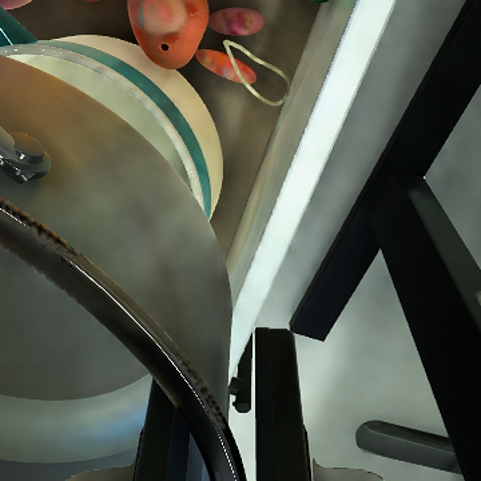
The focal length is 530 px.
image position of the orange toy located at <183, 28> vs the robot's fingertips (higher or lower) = higher
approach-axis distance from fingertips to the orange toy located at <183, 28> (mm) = 147
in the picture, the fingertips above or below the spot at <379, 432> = above
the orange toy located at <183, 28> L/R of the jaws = left
